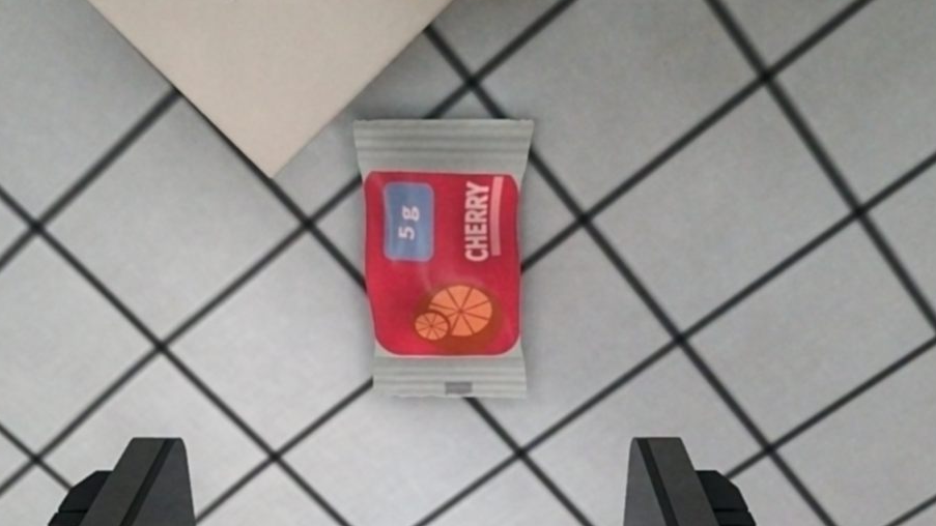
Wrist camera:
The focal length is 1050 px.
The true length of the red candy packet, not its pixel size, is 6.4 centimetres.
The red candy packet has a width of 3.4 centimetres.
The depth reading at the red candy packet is 22.5 centimetres.
